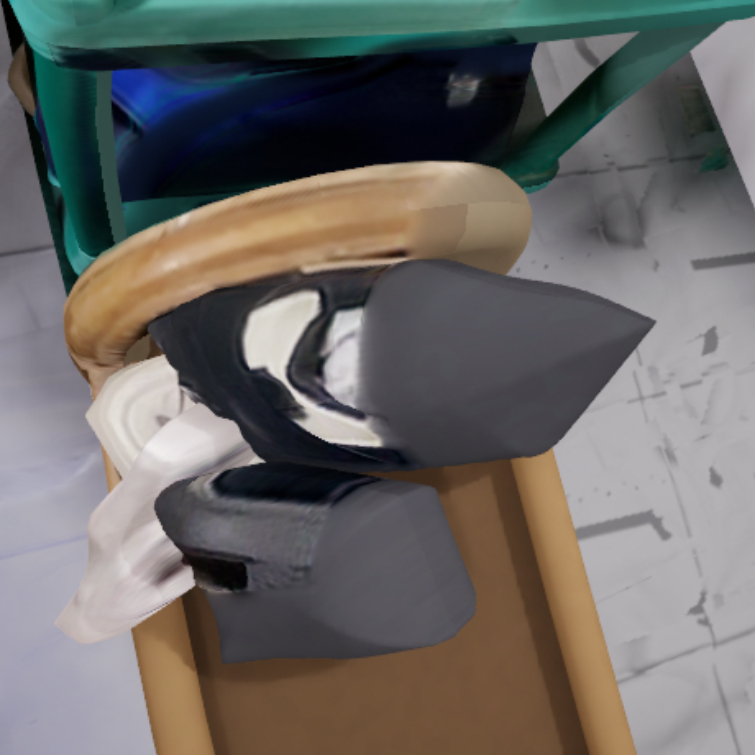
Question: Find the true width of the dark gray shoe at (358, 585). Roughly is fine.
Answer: Somewhere near 10 centimeters.

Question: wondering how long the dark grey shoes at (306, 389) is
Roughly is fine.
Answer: 19 centimeters or so.

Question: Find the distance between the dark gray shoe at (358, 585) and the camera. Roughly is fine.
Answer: I'd say 25 centimeters.

